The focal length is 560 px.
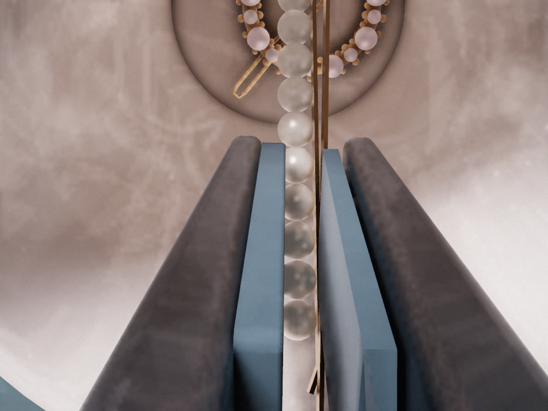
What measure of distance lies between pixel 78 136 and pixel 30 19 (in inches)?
1.15

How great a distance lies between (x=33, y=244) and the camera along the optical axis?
7.4 cm

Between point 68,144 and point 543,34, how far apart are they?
0.067 metres

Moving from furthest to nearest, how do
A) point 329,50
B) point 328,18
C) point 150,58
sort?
point 329,50
point 150,58
point 328,18

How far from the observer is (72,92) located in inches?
3.36

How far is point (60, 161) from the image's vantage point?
82 mm

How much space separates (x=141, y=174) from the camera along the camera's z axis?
0.108 meters

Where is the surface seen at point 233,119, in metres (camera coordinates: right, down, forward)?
(-0.012, -0.025, 0.162)

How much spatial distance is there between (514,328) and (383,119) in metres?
0.081

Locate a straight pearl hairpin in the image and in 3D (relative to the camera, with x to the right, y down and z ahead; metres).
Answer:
(295, 67), at (0.003, -0.021, 0.083)

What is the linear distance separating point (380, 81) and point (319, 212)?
3.55 inches

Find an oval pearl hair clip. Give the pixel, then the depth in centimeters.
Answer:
[270, 52], 14.6 centimeters

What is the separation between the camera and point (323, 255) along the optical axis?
0.222ft

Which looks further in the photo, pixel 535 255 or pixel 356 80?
pixel 356 80

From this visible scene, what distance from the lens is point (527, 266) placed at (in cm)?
7.5

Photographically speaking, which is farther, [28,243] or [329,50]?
[329,50]

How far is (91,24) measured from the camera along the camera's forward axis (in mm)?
86

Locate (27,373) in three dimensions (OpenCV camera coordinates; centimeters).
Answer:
(-3.0, 2.1, 6.8)

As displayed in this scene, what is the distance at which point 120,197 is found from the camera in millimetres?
98
